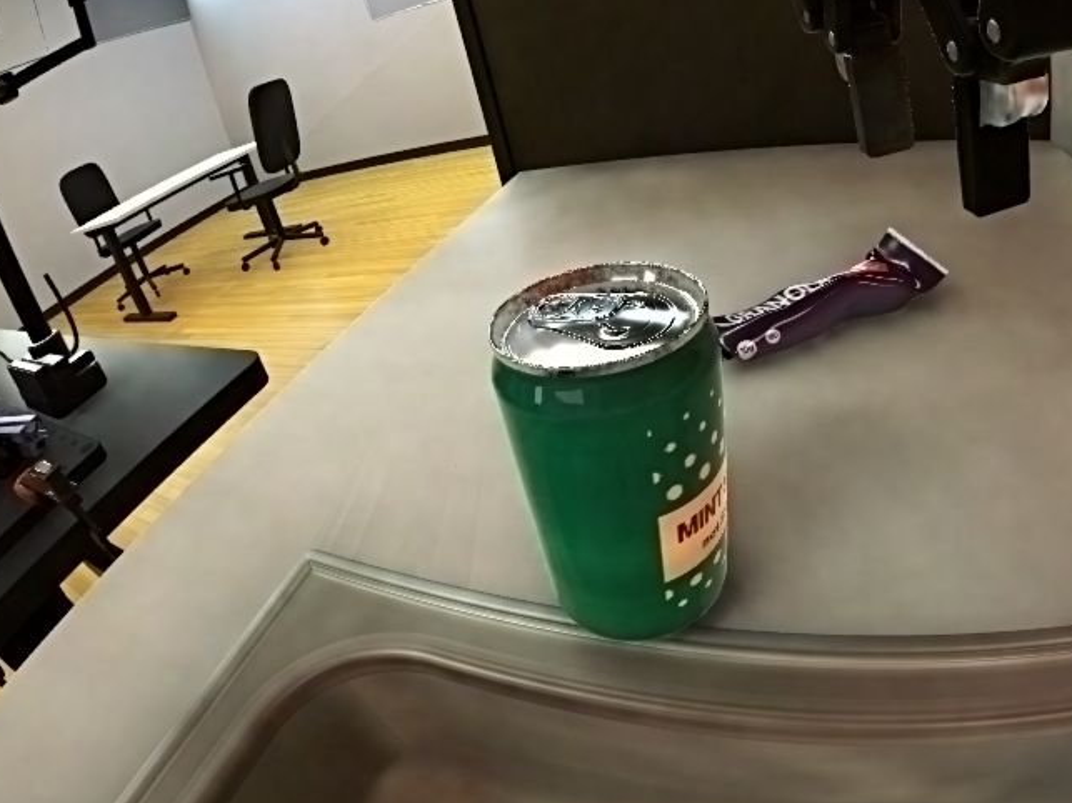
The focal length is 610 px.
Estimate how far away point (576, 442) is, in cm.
12.7
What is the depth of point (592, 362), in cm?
12.7
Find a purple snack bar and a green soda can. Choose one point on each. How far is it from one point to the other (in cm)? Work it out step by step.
Purple snack bar: pixel (814, 312), depth ≈ 26.6 cm
Green soda can: pixel (611, 468), depth ≈ 12.8 cm
Gap across the image ≈ 12.9 cm
Depth gap = 26.6 − 12.8 = 13.8 cm
Straight-line distance = √(gap across the image² + depth gap²) = √(12.9² + 13.8²) = 18.9 cm
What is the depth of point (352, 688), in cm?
18.6
